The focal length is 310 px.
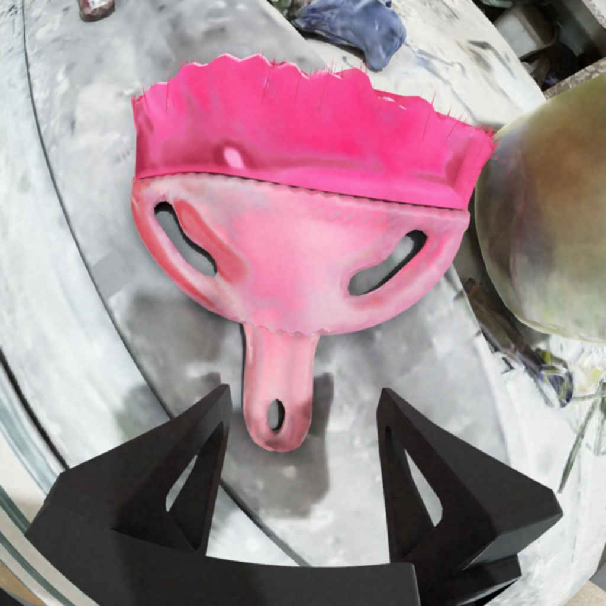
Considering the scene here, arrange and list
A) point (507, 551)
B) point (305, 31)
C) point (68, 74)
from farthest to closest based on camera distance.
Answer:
point (305, 31)
point (68, 74)
point (507, 551)

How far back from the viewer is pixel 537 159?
0.353 ft

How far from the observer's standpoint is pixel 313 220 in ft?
0.41

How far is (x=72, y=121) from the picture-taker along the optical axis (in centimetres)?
12.5

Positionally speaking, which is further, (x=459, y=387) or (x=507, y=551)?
(x=459, y=387)

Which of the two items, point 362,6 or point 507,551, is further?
point 362,6

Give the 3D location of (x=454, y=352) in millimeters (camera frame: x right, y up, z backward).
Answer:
(79, -26, -146)

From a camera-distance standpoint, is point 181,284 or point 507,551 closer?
point 507,551

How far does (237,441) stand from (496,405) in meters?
0.15

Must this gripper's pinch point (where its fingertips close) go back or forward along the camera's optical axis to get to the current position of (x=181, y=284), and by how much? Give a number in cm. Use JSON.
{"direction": "forward", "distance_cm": 2.1}

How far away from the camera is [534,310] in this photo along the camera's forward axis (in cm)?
14.7

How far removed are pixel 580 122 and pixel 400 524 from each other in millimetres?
176

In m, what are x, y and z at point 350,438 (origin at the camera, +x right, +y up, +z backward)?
(0.027, -0.078, -0.163)

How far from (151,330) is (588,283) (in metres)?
0.21

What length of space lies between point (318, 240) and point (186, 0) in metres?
0.19

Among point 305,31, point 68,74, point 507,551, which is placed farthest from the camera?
point 305,31

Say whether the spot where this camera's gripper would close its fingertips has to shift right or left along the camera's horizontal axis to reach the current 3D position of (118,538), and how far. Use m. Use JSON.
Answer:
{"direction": "left", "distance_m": 0.031}

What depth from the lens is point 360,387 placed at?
0.16m

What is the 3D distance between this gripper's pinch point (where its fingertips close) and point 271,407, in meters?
0.04

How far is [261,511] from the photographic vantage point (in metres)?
0.15

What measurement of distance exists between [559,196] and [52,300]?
0.27m

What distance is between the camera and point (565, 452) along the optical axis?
218 millimetres

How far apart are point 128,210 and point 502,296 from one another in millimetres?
228

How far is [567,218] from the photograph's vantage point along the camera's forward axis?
0.320 feet

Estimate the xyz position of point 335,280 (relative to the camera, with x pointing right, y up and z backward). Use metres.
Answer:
(0.014, 0.010, -0.130)

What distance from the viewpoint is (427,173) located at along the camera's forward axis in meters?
0.12

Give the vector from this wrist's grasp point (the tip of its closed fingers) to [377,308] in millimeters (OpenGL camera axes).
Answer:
(31, 35, -15)
